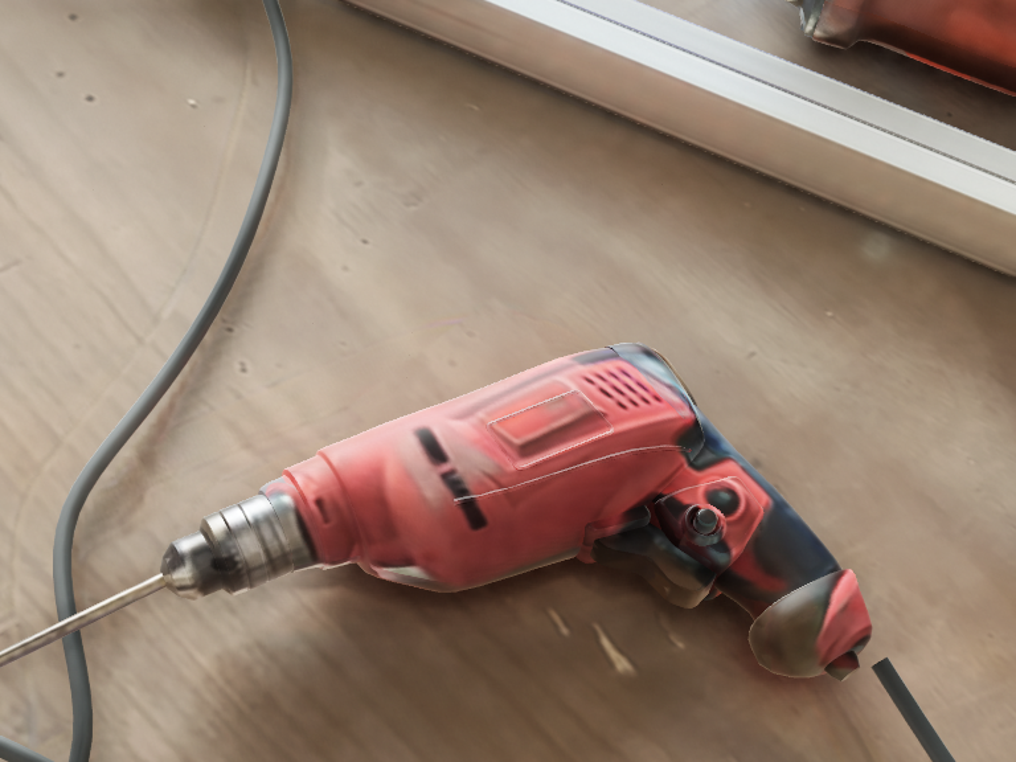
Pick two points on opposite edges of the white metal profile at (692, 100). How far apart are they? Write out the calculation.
Real size: about 4.6 cm
Endpoints: (677, 139), (709, 60)
Size in the image = sqrt((709 - 677)^2 + (139 - 60)^2) = 85 px
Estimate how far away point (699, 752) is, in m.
0.692
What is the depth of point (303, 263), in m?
0.808
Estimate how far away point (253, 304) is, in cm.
79.3
